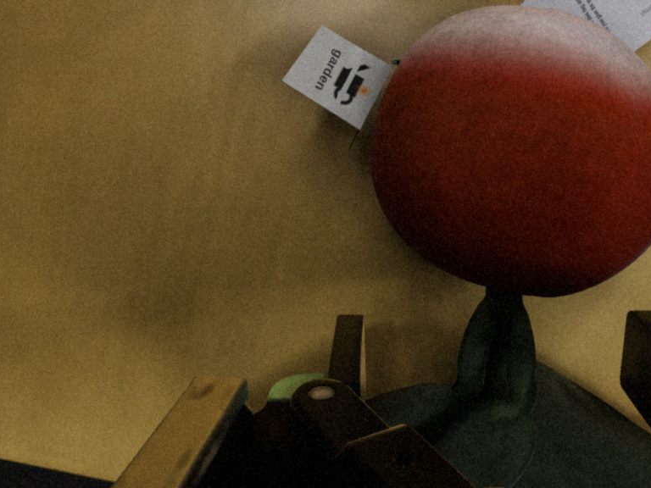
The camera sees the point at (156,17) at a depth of 20.2 centimeters.
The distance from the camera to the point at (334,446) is 10.3 centimeters.
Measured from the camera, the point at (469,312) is 22.2 centimeters away.
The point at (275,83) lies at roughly 20.5 centimeters from the camera.
